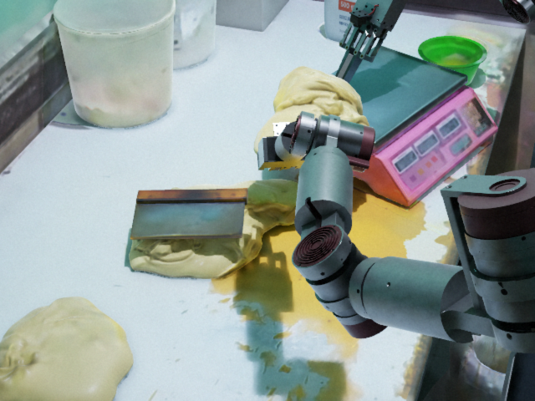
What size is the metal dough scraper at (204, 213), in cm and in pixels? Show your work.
Actual size ≈ 19.8 cm
Edges: (133, 214), (244, 213)
Apparent size = √((244 − 133)² + (214 − 213)²) = 111 px
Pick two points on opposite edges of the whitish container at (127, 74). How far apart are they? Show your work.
Actual size ≈ 22.5 cm
Edges: (67, 73), (172, 66)
Apparent size = √((172 − 67)² + (73 − 66)²) = 105 px
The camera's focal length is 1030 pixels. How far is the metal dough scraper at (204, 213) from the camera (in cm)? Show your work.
Distance from the camera = focal length × actual size / apparent size = 1030 × 19.8 / 111 = 183.7 cm
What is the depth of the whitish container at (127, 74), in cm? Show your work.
Distance from the camera = focal length × actual size / apparent size = 1030 × 22.5 / 105 = 220.7 cm
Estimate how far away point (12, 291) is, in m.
1.787
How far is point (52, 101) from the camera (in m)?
2.292
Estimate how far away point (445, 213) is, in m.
1.934
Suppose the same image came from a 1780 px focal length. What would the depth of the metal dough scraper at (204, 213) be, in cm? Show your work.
Distance from the camera = focal length × actual size / apparent size = 1780 × 19.8 / 111 = 317.5 cm
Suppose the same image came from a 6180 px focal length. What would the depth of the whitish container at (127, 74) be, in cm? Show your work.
Distance from the camera = focal length × actual size / apparent size = 6180 × 22.5 / 105 = 1324.3 cm
